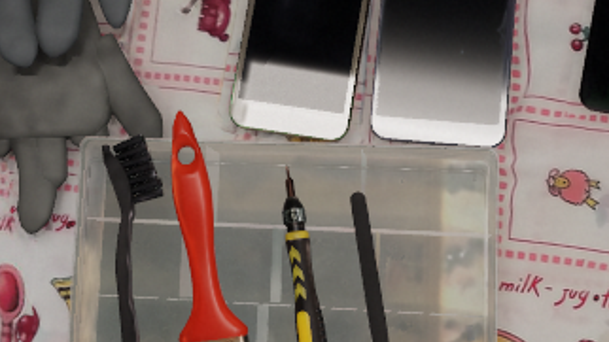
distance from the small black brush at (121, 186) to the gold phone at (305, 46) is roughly 6 inches
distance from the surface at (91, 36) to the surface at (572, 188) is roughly 12 inches
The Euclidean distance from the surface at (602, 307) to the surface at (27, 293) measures 14 inches.
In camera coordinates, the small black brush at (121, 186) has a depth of 26 inches.
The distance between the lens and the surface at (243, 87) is 28 inches.
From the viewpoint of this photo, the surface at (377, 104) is 28 inches away.
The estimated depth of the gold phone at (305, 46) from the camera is 28 inches.
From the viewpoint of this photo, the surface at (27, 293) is 29 inches away.
